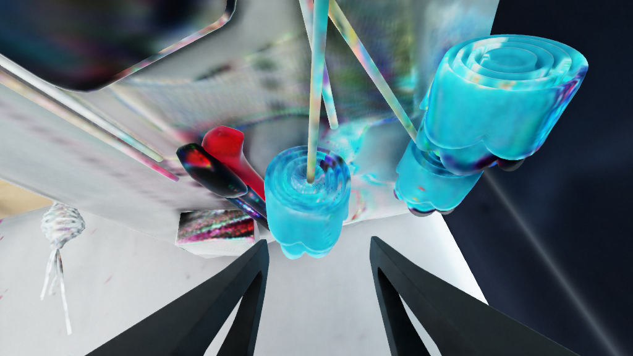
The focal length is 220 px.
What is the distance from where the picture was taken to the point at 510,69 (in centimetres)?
7.9

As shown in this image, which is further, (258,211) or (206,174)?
(258,211)

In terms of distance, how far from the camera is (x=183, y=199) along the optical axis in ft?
0.53

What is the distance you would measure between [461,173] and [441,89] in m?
0.04

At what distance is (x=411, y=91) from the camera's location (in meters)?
0.12

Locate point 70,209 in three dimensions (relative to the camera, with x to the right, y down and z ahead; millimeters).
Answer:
(-328, 43, 289)

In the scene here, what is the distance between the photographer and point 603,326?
11.3 cm

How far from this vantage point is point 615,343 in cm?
11.0

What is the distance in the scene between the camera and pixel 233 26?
77mm

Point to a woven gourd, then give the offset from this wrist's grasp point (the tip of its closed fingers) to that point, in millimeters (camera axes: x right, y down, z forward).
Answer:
[69,222], offset (-320, 21, 167)

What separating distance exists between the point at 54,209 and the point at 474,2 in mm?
460

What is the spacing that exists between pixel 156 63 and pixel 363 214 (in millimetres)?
200

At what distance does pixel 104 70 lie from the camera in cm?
7.1

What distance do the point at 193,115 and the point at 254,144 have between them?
0.04m

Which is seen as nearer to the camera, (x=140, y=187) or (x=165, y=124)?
(x=165, y=124)

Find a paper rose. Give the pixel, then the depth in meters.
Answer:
(308,188), 0.108 meters

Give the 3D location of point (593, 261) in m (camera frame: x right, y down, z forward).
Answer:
(0.139, 0.042, 0.109)

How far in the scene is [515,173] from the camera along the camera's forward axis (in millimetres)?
140

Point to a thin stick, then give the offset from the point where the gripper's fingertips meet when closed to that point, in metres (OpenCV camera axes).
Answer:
(50, 90), offset (-0.099, -0.068, -0.032)
